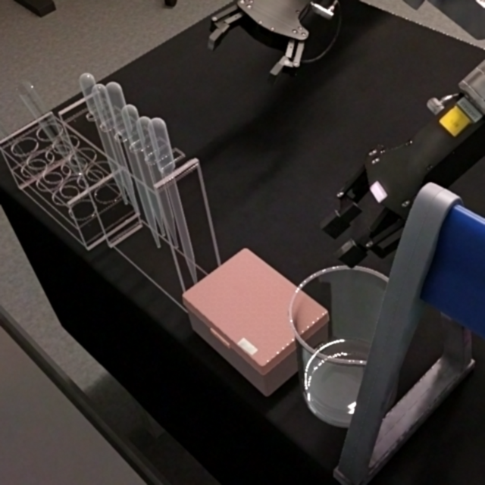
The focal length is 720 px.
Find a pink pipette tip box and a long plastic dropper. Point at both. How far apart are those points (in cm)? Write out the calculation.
Pink pipette tip box: at (258, 314), depth ≈ 65.7 cm
Long plastic dropper: at (158, 143), depth ≈ 58.2 cm
Difference across the image ≈ 16.8 cm
Depth difference = 65.7 - 58.2 = 7.5 cm
Straight-line distance = √(difference across the image² + depth difference²) = √(16.8² + 7.5²) = 18.4 cm
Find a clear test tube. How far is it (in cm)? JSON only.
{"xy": [35, 102], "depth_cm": 73.7}
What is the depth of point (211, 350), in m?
0.70
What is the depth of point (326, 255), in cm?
76.7
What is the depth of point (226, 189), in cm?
85.2
